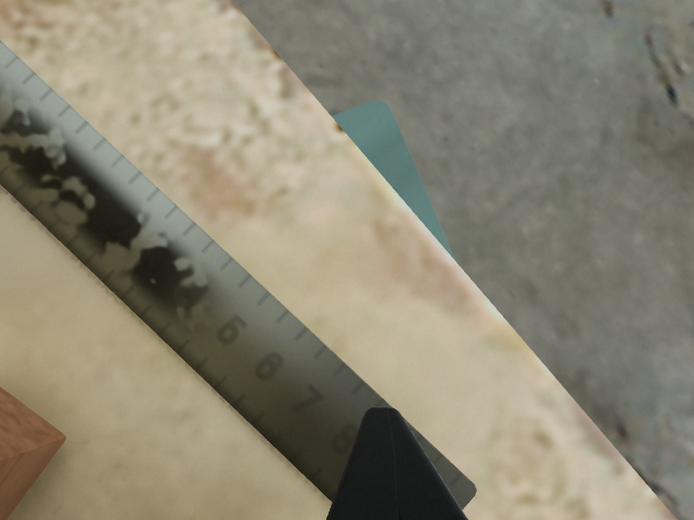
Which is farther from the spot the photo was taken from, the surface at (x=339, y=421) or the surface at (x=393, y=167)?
the surface at (x=393, y=167)

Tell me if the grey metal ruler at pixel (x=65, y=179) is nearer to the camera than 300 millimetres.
yes

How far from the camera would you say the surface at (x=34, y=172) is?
133 millimetres

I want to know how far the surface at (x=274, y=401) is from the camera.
129 millimetres

